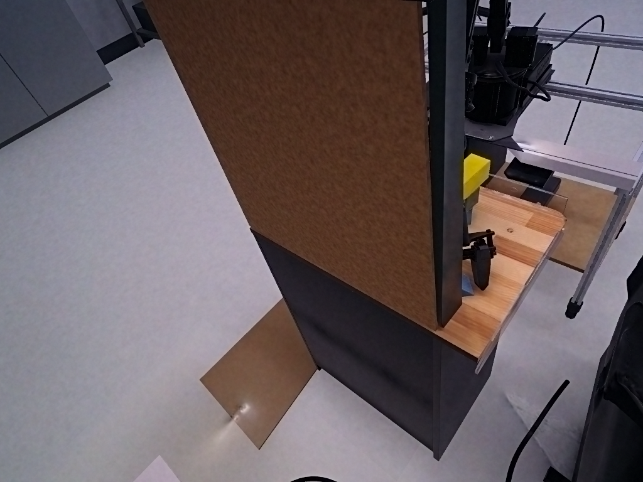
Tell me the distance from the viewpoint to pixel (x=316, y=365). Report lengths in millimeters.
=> Its depth is about 1027mm.
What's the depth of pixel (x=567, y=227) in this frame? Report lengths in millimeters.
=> Its depth is about 979mm.
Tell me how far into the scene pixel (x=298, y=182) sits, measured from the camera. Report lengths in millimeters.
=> About 452mm from the camera.
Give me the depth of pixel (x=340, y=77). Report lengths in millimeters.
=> 302mm from the camera.
